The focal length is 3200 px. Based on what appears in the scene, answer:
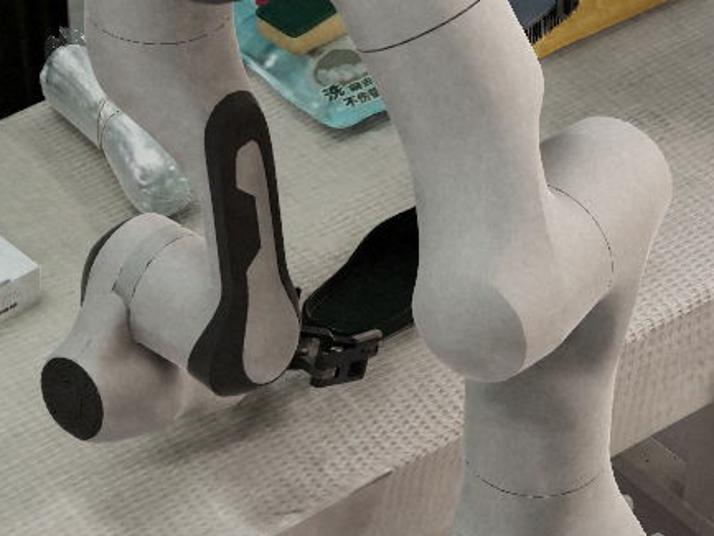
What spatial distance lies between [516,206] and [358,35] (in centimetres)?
16.1

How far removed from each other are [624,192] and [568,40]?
2.762 ft

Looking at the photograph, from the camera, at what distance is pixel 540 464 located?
2352mm

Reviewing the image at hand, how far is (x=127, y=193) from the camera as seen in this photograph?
2878 millimetres

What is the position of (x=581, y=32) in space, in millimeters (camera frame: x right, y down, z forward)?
(218, -230, 3115)

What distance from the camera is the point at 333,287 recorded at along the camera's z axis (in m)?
2.798

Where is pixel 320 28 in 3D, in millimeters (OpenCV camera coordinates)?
(-35, -229, 3062)

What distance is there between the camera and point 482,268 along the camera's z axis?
7.206 ft

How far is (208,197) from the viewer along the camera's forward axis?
237.0 centimetres

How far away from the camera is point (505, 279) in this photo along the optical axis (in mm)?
2194

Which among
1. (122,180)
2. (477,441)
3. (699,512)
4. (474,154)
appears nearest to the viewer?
(474,154)

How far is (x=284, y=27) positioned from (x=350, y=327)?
0.416 m

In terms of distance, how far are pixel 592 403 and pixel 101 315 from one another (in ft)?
1.317

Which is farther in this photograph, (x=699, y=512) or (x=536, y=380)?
(x=699, y=512)

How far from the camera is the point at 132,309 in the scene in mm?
2470

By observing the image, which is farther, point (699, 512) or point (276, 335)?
point (699, 512)

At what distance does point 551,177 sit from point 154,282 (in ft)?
1.173

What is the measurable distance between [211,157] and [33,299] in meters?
0.490

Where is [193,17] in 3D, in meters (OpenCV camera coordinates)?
(-0.118, -0.181, 2.309)

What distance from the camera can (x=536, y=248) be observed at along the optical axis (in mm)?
2209

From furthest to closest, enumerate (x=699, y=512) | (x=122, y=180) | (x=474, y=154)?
(x=699, y=512) > (x=122, y=180) > (x=474, y=154)

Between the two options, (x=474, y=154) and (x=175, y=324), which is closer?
(x=474, y=154)

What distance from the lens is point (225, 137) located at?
2344 mm
